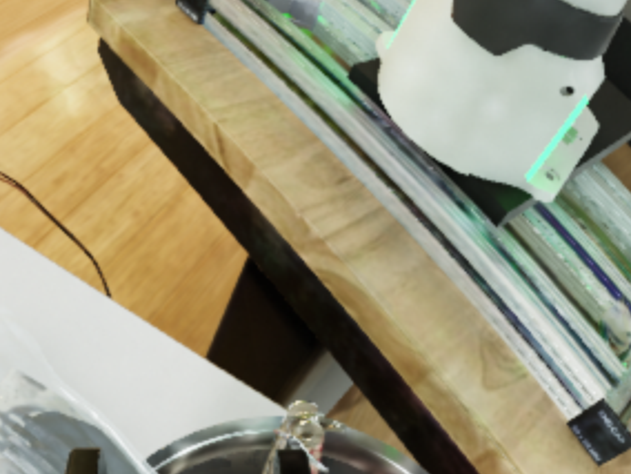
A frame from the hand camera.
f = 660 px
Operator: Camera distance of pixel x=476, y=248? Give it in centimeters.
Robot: 43.2 centimeters
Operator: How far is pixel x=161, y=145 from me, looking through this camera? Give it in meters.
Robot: 0.562 meters
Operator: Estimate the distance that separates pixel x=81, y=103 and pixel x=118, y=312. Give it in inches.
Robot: 51.1 inches
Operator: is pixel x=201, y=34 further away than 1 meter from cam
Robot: No
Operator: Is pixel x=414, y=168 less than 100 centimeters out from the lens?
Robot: Yes
